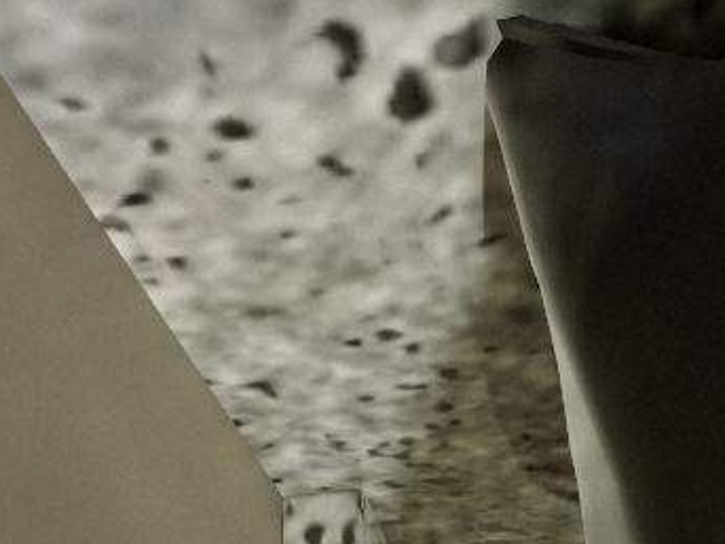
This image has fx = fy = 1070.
Estimate the true distance between point [201, 329] and point [396, 170]. Use cm.
5.1 centimetres.
Between point [17, 236] and point [328, 528], how far is it, in cm?
14.0 centimetres.
Please estimate how far point [246, 460] lies from point [24, 331]. Use cm.
10.6 centimetres.
